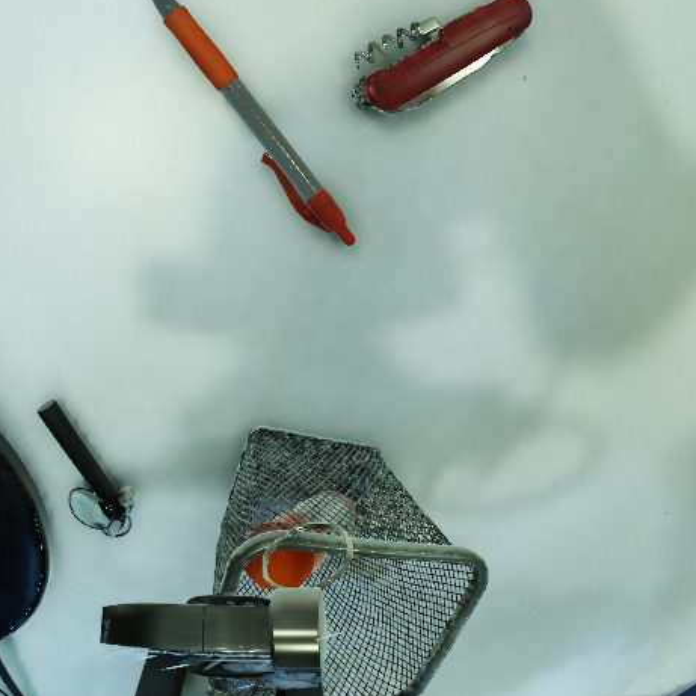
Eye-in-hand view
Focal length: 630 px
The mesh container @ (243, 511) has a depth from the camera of 24.3 centimetres.
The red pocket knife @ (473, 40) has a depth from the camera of 24.2 centimetres.
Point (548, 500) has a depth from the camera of 37.0 centimetres.
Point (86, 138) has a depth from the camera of 23.8 centimetres.
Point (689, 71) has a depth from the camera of 29.0 centimetres.
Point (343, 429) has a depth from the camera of 31.6 centimetres.
